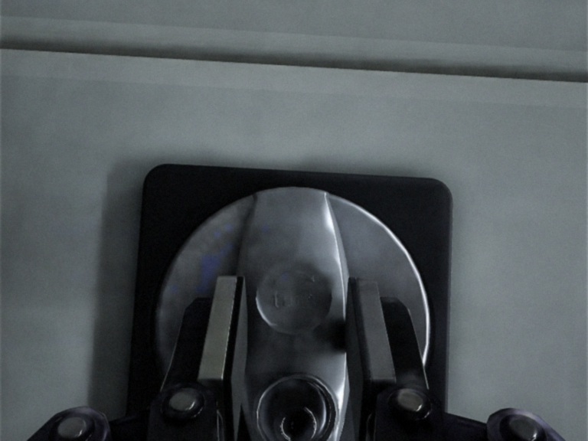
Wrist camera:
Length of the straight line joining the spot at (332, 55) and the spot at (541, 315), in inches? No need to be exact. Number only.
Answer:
4
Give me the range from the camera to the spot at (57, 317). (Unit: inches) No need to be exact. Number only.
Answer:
7
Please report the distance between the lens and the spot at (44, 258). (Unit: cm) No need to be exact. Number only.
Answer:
17
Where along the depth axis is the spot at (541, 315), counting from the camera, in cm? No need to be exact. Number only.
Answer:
17
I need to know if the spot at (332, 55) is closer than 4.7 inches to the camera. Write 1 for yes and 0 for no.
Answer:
0
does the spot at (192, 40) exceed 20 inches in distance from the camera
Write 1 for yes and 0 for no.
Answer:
0
